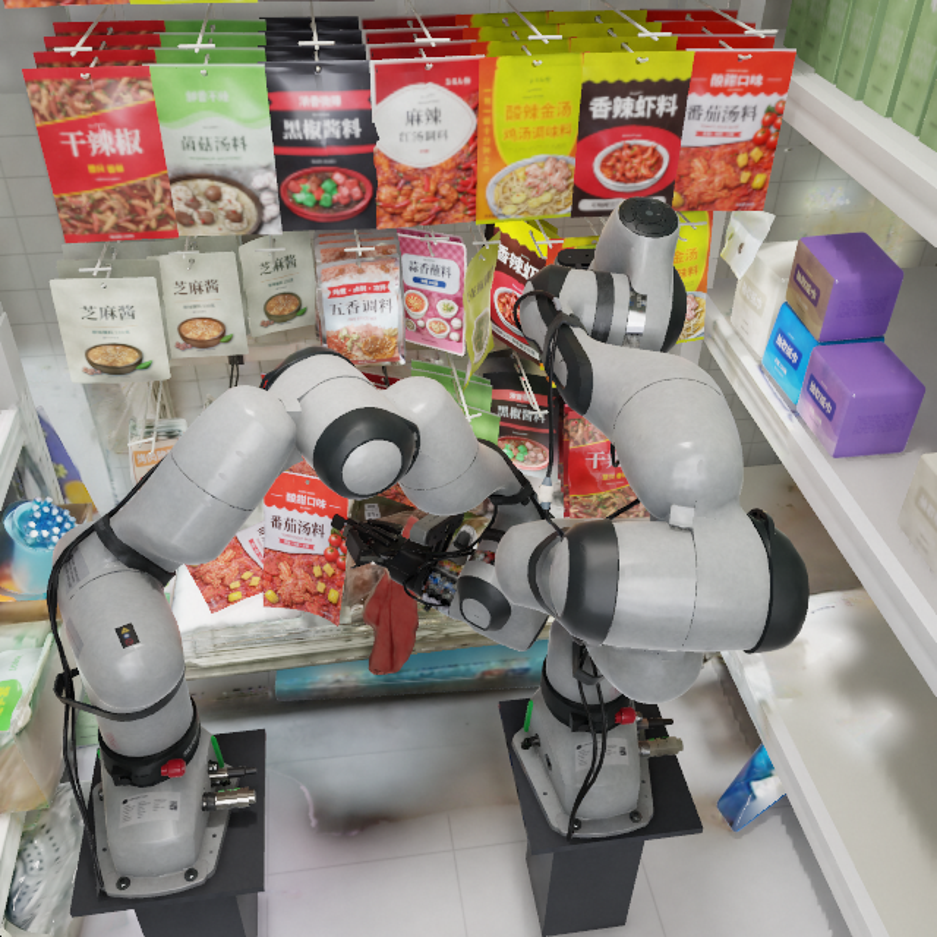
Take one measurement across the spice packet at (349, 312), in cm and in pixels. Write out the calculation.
Real size: about 12.2 cm
Edges: (319, 314), (402, 309)
Size in the image = sqrt((402 - 319)^2 + (314 - 309)^2) = 83 px
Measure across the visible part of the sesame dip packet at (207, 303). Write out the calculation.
Real size: about 11.2 cm
Edges: (165, 309), (241, 299)
Size in the image = sqrt((241 - 165)^2 + (309 - 299)^2) = 77 px
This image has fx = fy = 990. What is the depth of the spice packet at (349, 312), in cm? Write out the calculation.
Depth = focal length * real size / size in the image = 990 * 12.2 / 83 = 145.5 cm
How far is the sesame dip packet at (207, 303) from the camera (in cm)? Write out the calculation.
Depth = focal length * real size / size in the image = 990 * 11.2 / 77 = 144.0 cm
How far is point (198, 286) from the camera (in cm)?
146.0
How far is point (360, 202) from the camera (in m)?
1.327
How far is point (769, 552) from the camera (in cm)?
81.9
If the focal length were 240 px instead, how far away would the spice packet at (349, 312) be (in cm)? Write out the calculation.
Depth = focal length * real size / size in the image = 240 * 12.2 / 83 = 35.3 cm
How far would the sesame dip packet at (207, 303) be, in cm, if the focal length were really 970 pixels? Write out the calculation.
Depth = focal length * real size / size in the image = 970 * 11.2 / 77 = 141.1 cm
